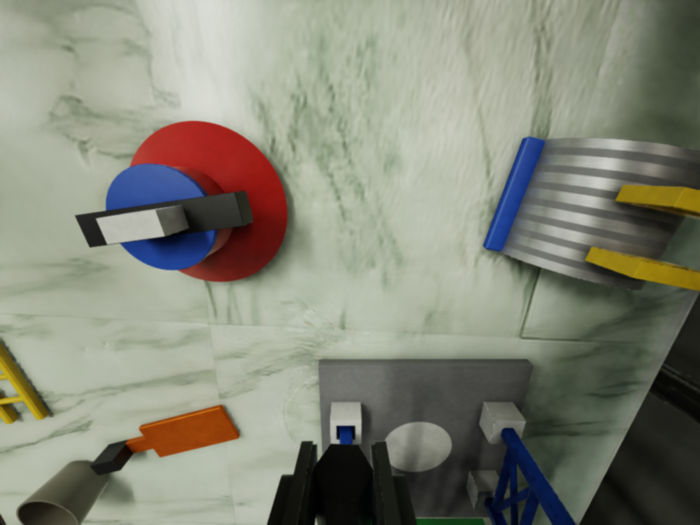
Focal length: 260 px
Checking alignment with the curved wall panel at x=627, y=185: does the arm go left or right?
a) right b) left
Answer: a
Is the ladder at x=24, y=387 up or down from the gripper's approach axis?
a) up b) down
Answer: b
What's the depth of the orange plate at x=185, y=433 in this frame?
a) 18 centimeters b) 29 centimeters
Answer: b
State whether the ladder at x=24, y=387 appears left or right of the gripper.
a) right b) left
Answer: b
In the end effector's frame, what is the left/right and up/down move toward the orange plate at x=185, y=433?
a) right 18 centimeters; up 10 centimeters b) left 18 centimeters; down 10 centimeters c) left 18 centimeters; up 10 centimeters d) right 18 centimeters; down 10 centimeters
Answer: b
